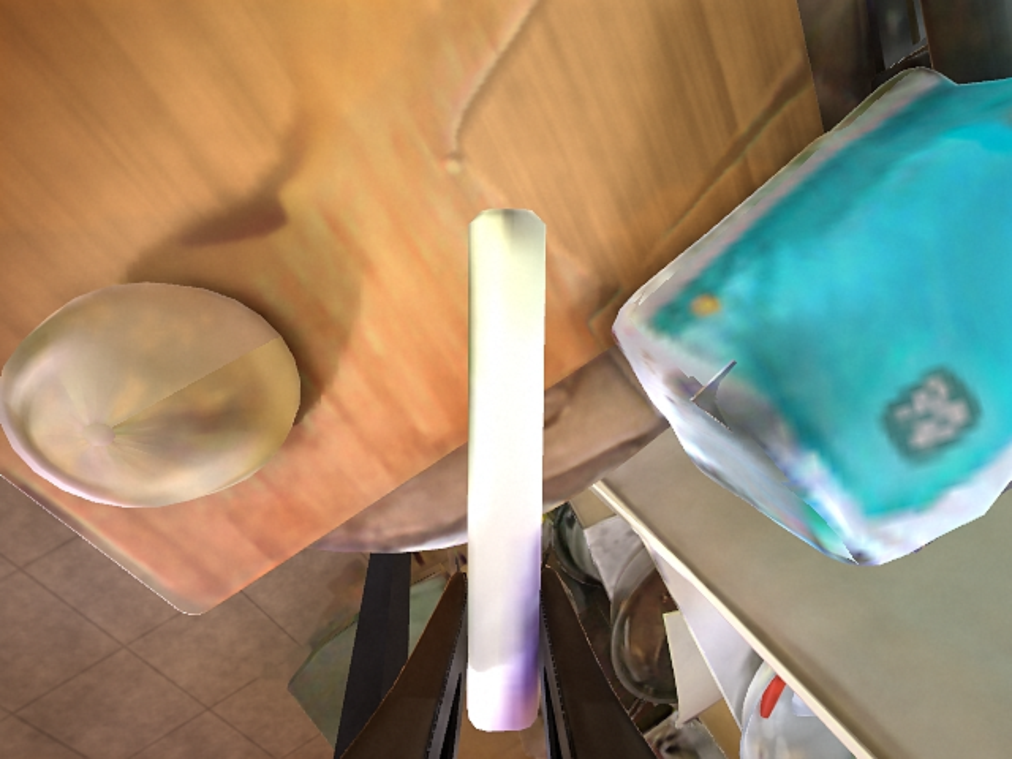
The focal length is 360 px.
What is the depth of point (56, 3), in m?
0.09
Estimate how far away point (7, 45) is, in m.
0.09
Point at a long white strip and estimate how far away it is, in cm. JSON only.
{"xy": [494, 434], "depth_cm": 6.7}
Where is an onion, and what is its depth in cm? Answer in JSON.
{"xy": [204, 421], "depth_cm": 9.3}
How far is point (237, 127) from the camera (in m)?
0.11
